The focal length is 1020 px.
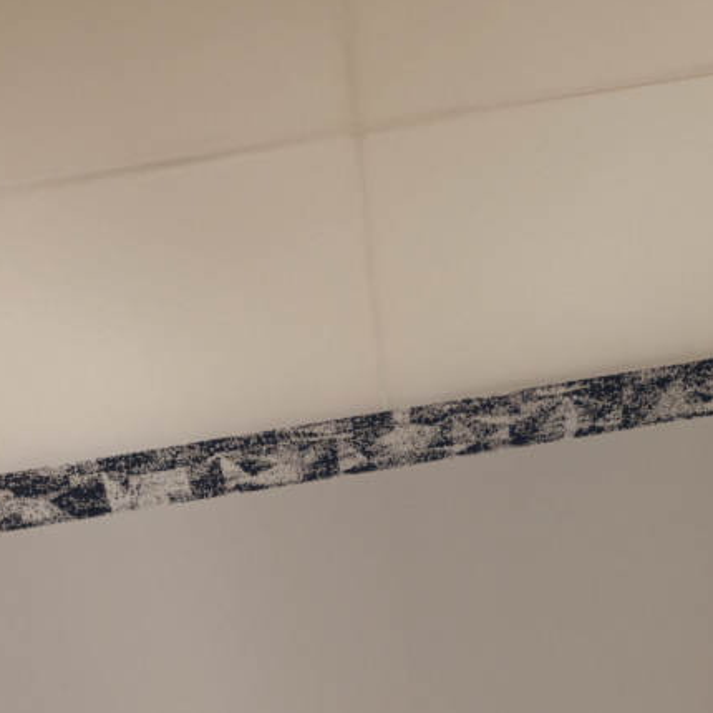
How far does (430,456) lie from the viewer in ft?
1.832

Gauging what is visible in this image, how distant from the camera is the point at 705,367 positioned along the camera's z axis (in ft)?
1.807

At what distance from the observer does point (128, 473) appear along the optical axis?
53.3 centimetres

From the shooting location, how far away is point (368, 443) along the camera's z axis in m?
0.546

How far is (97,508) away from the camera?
1.783ft

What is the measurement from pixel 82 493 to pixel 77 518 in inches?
0.70

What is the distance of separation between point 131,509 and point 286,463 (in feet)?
0.282

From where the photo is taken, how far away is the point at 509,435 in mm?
558

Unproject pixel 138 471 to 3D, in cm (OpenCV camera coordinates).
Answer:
(-11.4, 5.9, 53.3)

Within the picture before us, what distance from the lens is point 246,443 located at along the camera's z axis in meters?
0.533

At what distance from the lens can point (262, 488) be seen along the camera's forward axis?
55.3cm

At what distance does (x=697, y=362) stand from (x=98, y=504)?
32.2cm

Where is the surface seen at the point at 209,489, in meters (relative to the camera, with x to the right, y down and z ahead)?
(-0.079, 0.070, 0.548)

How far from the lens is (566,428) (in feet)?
1.842

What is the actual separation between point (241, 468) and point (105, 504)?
7.5cm

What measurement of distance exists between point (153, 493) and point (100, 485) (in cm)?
2.8

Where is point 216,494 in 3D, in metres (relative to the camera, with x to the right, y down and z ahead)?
(-0.075, 0.073, 0.551)
